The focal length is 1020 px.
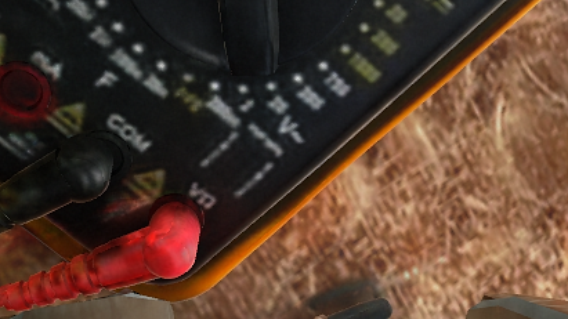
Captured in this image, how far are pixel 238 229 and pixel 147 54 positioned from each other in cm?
3.9

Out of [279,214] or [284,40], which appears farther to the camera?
[279,214]

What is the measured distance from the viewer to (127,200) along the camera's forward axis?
0.195 m

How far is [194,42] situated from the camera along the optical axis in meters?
0.180

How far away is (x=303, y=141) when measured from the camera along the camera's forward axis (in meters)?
0.189

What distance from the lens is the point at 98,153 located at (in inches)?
7.30

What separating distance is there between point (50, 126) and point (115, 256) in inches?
1.06

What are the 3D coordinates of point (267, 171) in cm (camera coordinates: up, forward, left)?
(-0.2, 19.2, 0.3)

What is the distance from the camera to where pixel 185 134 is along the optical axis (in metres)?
0.189

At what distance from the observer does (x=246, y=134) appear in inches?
7.42

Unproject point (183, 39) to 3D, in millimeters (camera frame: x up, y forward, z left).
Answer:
(21, 180, 18)

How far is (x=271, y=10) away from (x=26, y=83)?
4.7 cm

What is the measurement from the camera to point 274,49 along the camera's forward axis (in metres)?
0.177

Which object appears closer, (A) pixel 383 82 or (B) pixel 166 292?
(A) pixel 383 82

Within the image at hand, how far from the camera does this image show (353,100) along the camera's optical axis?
0.185 meters

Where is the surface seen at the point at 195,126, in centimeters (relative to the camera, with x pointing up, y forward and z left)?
(0.6, 18.8, 1.6)

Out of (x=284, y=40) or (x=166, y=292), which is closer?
(x=284, y=40)

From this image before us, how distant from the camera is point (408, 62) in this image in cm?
18.1

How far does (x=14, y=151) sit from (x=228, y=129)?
0.132 feet
